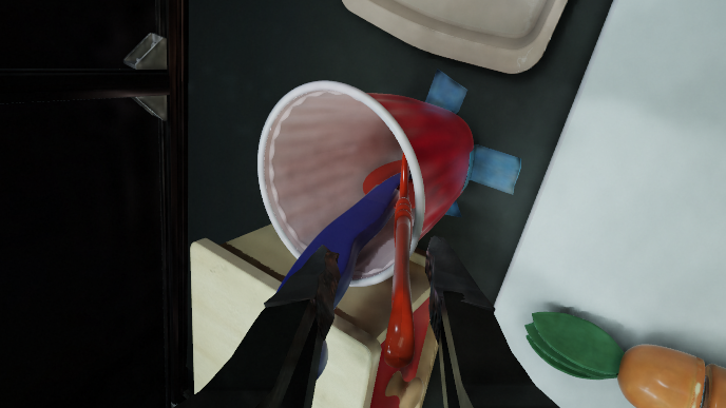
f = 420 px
The distance between the lens and the orange carrot at (652,390) is 198 mm.
The depth of the spot at (244,115) is 391 mm.
Between the red cup at (337,158) and the orange carrot at (652,390), the distance is 215 mm.
The camera depth at the red cup at (337,158) is 263 mm.
Measured from the camera, the red knife at (403,348) is 107 mm away.
Judging by eye, the spot at (64,177) is 403 mm from the camera.
The range from the camera to the spot at (581,157) is 221 mm.
